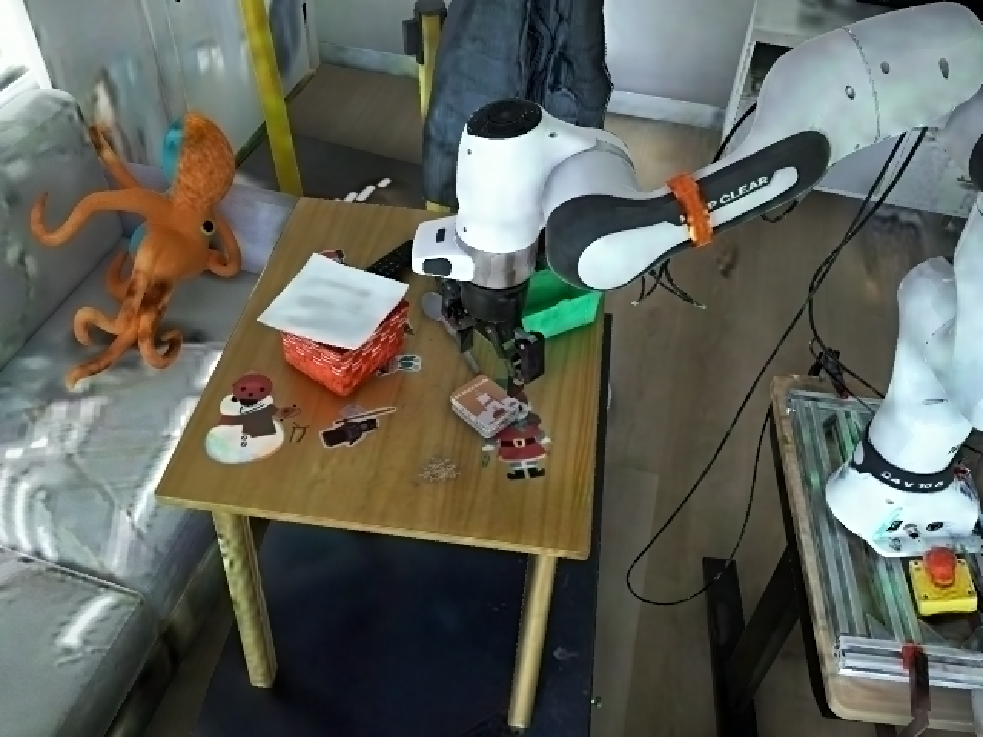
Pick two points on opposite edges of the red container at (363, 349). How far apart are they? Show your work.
Physical span: about 14.4 cm
Edge pixels: (296, 367), (403, 340)
Apparent span = sqrt((403 - 296)^2 + (367 - 340)^2) = 110 px
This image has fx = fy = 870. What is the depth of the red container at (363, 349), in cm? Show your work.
Depth = focal length * physical span / apparent span = 870 * 14.4 / 110 = 113.9 cm
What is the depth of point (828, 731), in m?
1.795
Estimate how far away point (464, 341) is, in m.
1.060
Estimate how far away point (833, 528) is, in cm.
129.5
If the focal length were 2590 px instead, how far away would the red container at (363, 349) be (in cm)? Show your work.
Depth = focal length * physical span / apparent span = 2590 * 14.4 / 110 = 339.1 cm
